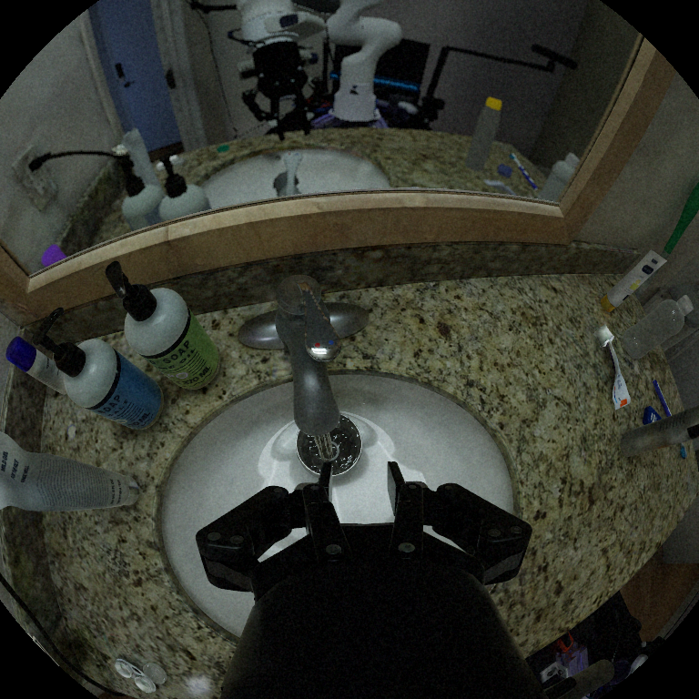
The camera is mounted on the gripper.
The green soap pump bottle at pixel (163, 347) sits 22 centimeters from the camera.
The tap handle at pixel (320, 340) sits 21 centimeters from the camera.
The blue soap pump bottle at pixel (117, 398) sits 22 centimeters from the camera.
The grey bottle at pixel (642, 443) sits 26 centimeters from the camera.
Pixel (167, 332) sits 22 centimeters from the camera.
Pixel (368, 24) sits 12 centimeters from the camera.
